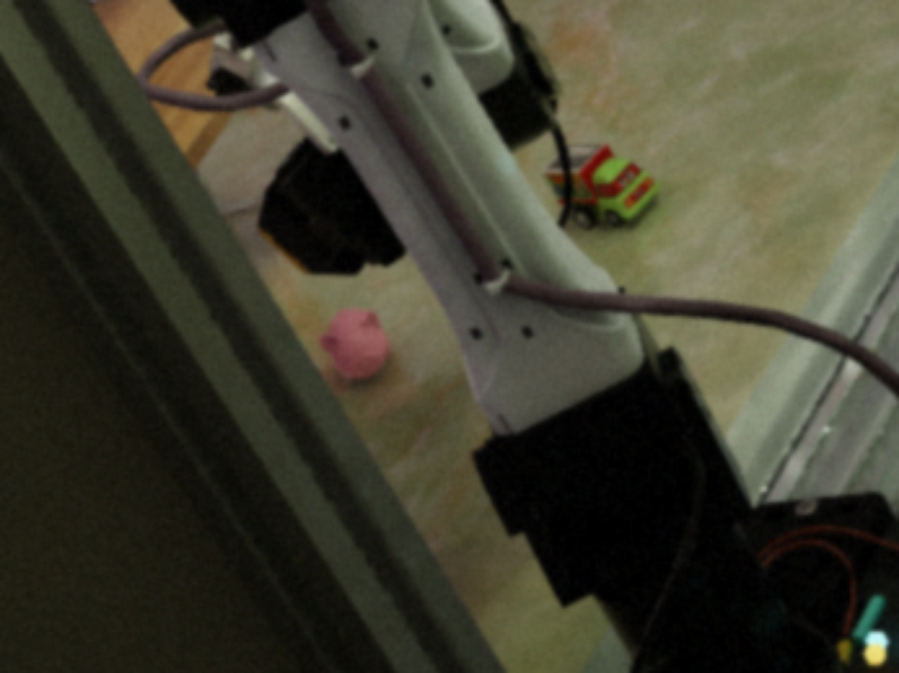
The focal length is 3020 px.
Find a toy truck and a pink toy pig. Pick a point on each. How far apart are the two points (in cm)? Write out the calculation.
Toy truck: at (599, 182), depth ≈ 157.5 cm
Pink toy pig: at (361, 345), depth ≈ 157.6 cm
Gap in the image plane ≈ 15.1 cm
Depth gap = 157.6 − 157.5 = 0.1 cm
Straight-line distance = √(gap in the image plane² + depth gap²) = √(15.1² + 0.1²) = 15.1 cm
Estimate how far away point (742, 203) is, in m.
1.533
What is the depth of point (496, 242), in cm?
109.0
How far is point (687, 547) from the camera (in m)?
1.091
